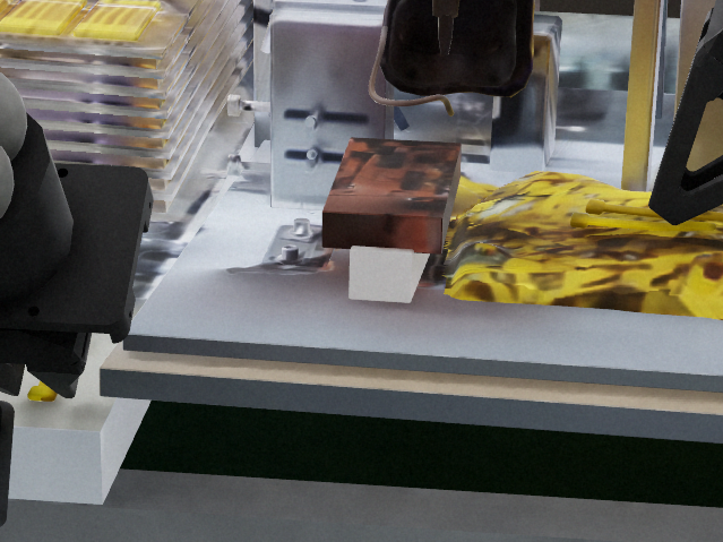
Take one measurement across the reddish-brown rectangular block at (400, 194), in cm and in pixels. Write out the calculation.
Real size ≈ 5.3 cm
Edges: (329, 191), (454, 198)
Size in the image = √((454 - 329)² + (198 - 191)²) = 125 px
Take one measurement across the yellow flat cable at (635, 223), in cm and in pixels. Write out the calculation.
Real size ≈ 5.9 cm
Edges: (571, 219), (713, 230)
Size in the image = √((713 - 571)² + (230 - 219)²) = 142 px
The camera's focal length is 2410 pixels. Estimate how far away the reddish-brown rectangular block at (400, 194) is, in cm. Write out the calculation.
Distance from the camera = focal length · real size / size in the image = 2410 · 5.3 / 125 = 102.2 cm
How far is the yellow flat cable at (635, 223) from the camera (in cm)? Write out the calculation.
Distance from the camera = focal length · real size / size in the image = 2410 · 5.9 / 142 = 100.1 cm
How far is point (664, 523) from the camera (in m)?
0.905
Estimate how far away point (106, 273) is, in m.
0.826
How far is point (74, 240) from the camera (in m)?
0.834
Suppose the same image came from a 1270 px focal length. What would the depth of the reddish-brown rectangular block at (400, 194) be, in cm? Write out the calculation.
Distance from the camera = focal length · real size / size in the image = 1270 · 5.3 / 125 = 53.8 cm
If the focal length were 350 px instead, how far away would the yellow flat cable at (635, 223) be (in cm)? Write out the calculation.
Distance from the camera = focal length · real size / size in the image = 350 · 5.9 / 142 = 14.5 cm
